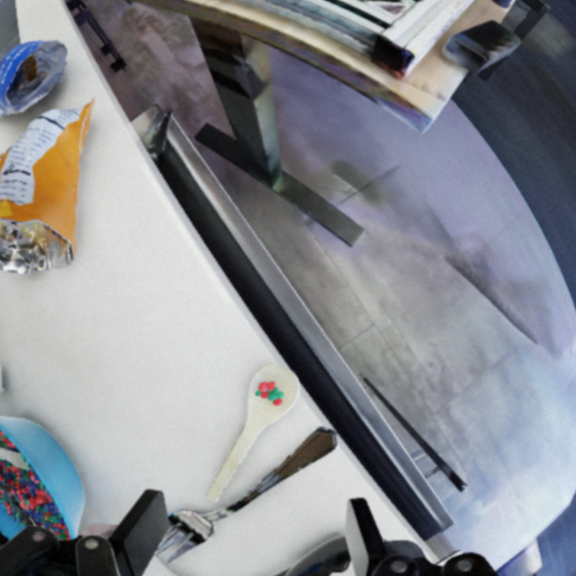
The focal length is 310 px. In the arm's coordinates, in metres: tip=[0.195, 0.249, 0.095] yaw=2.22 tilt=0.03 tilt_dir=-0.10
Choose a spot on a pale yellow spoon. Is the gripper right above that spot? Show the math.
Pale yellow spoon: pixel (251, 429)
Going straight down, the gripper lands at: (270, 418)
Offset right in the image ≈ -0.014 m
Offset up in the image ≈ -0.010 m
Image right, in the arm's axes = (cos(yaw), sin(yaw)) = (cos(2.22), sin(2.22)) = (-0.605, 0.797)
Image up, in the arm's axes = (-sin(yaw), cos(yaw)) = (-0.797, -0.605)
Move = offset right × image right + offset up × image up = -0.014 × (-0.605, 0.797) + (-0.010) × (-0.797, -0.605) = (0.016, -0.005) m
Target = tip + move = (0.195, 0.249) + (0.016, -0.005) = (0.211, 0.244) m
Length of the move = √(0.016² + (-0.005)²) = 0.017 m
Lined up (within 0.02 m)? 0.017 < 0.02, so yes
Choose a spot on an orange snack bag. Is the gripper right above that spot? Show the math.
Orange snack bag: pixel (23, 236)
Going straight down, the gripper lands at: (270, 418)
Offset right in the image ≈ -0.239 m
Offset up in the image ≈ 0.146 m
Image right, in the arm's axes = (cos(yaw), sin(yaw)) = (cos(2.22), sin(2.22)) = (-0.605, 0.797)
Image up, in the arm's axes = (-sin(yaw), cos(yaw)) = (-0.797, -0.605)
Move = offset right × image right + offset up × image up = -0.239 × (-0.605, 0.797) + 0.146 × (-0.797, -0.605) = (0.028, -0.279) m
Target = tip + move = (0.195, 0.249) + (0.028, -0.279) = (0.223, -0.030) m
Length of the move = √(0.028² + (-0.279)²) = 0.280 m
Lined up (within 0.02 m)? 0.280 ≥ 0.02, so no
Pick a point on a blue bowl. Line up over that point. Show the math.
Blue bowl: pixel (51, 475)
Going straight down, the gripper lands at: (270, 418)
Offset right in the image ≈ -0.182 m
Offset up in the image ≈ -0.060 m
Image right, in the arm's axes = (cos(yaw), sin(yaw)) = (cos(2.22), sin(2.22)) = (-0.605, 0.797)
Image up, in the arm's axes = (-sin(yaw), cos(yaw)) = (-0.797, -0.605)
Move = offset right × image right + offset up × image up = -0.182 × (-0.605, 0.797) + (-0.060) × (-0.797, -0.605) = (0.158, -0.109) m
Target = tip + move = (0.195, 0.249) + (0.158, -0.109) = (0.353, 0.140) m
Length of the move = √(0.158² + (-0.109)²) = 0.192 m
Already lined up (within 0.02 m)? 0.192 ≥ 0.02, so no
